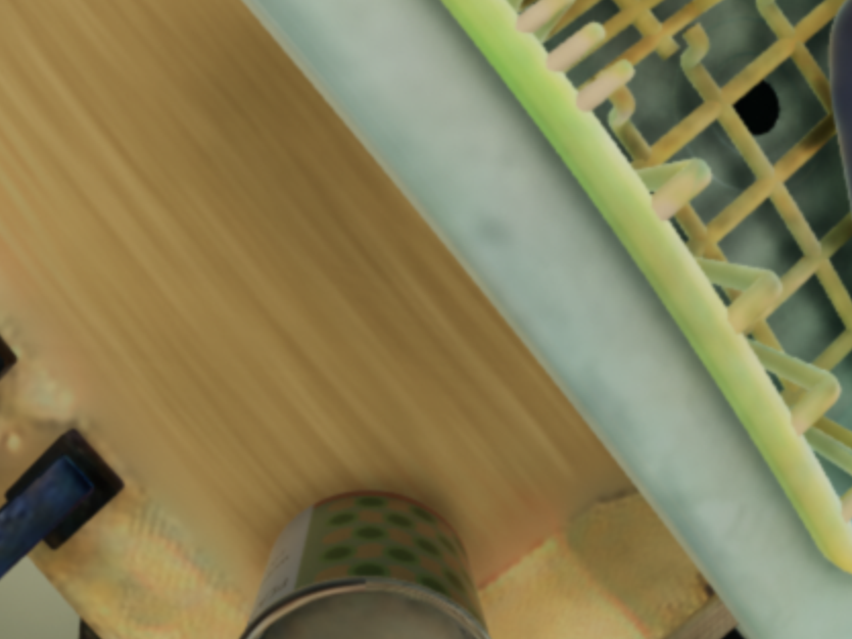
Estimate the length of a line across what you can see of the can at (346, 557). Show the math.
Real size ≈ 5.4 cm
Edges: (269, 555), (469, 562)
Size in the image = √((469 - 269)² + (562 - 555)²) = 200 px
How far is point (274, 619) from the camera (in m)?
0.152
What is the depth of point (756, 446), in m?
0.124
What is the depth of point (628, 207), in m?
0.115
